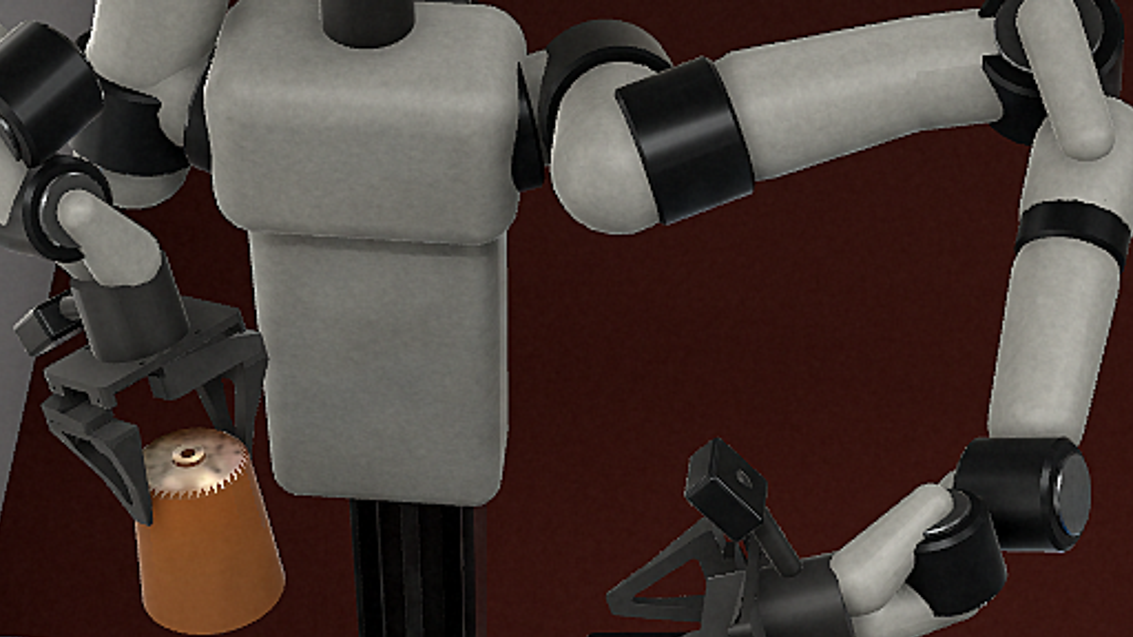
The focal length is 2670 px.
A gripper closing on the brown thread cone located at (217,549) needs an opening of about 0.08 meters.
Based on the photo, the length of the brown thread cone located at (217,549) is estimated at 0.12 meters.
